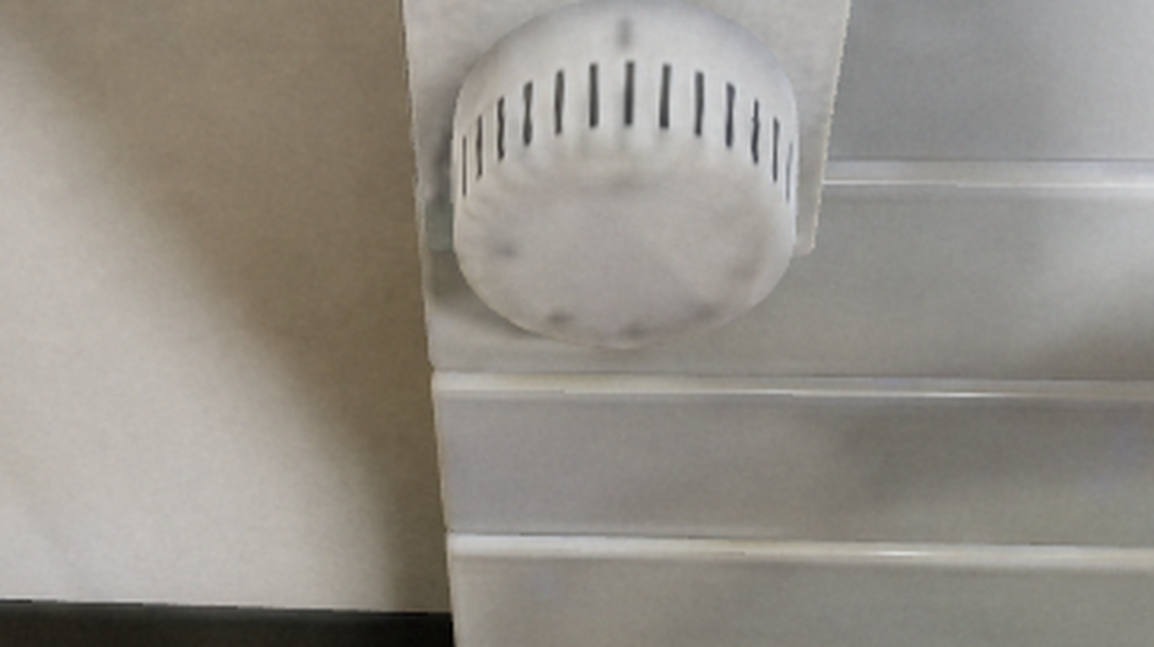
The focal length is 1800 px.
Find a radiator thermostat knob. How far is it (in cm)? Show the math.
Position in the image: (578, 198)
Edges: (454, 172), (798, 172)
Apparent size = 798 − 454 = 344 px
Physical size ≈ 6.0 cm
Depth = focal length × physical size ÷ apparent size = 1800 × 6.0 ÷ 344 = 31.4 cm
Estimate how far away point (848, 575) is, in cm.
48.8
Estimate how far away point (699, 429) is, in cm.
43.6
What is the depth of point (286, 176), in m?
0.563
